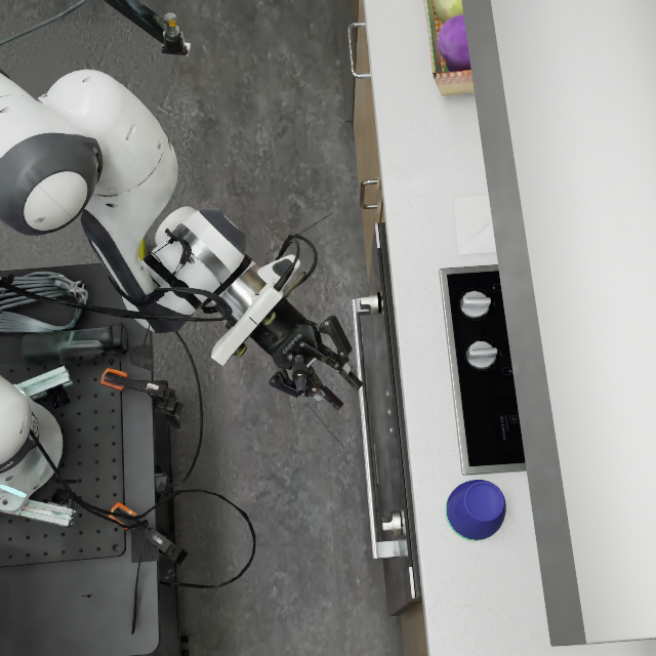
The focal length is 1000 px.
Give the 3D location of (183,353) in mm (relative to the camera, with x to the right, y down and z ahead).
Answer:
(-335, 58, 2324)

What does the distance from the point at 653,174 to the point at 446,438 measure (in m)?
0.727

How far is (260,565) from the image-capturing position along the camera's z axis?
217.1 centimetres

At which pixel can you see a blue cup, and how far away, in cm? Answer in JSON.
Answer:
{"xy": [478, 504], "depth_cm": 125.3}

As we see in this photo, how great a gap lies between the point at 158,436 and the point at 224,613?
40.7 centimetres

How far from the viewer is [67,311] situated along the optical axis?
1572 mm

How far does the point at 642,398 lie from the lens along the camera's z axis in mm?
661

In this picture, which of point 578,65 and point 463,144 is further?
point 463,144

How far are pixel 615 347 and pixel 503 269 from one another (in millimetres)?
165

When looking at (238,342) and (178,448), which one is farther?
(178,448)

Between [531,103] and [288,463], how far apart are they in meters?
1.577

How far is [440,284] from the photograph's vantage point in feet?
4.724

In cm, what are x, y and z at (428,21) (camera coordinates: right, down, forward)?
(14.8, -45.0, 146.6)

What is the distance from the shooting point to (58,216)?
95.0cm

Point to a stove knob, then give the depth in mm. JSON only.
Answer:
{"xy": [480, 303], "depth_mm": 1406}

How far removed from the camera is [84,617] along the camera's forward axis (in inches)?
56.08

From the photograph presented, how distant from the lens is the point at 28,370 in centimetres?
152.9

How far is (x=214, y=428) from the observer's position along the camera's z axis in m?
2.267

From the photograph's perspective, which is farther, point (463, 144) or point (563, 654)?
point (463, 144)
